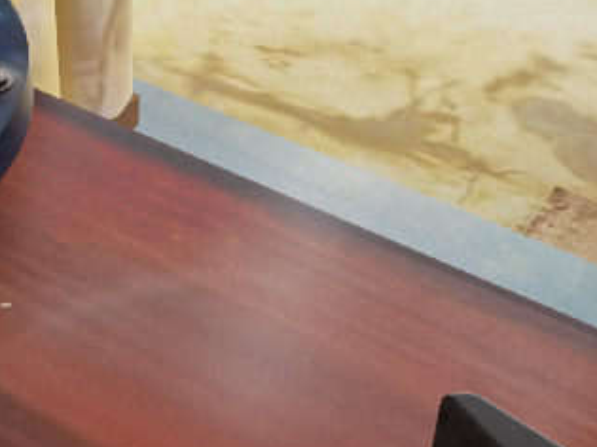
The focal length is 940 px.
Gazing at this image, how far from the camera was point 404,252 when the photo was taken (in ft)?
1.15

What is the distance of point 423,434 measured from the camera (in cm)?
29.6

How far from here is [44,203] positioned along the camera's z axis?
343 millimetres

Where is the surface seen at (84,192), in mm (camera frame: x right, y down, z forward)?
(-81, -12, 350)

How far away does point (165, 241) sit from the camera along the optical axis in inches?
13.31

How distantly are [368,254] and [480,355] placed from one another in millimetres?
54

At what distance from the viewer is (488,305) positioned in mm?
338

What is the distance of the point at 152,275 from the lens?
1.069ft

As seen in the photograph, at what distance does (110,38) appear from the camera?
0.65 metres

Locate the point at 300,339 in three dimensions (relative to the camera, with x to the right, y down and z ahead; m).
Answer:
(0.000, 0.039, 0.315)

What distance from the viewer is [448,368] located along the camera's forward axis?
1.037 feet

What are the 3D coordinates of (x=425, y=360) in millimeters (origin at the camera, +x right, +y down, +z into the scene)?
(41, 45, 317)

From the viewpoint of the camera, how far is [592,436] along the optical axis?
1.002ft
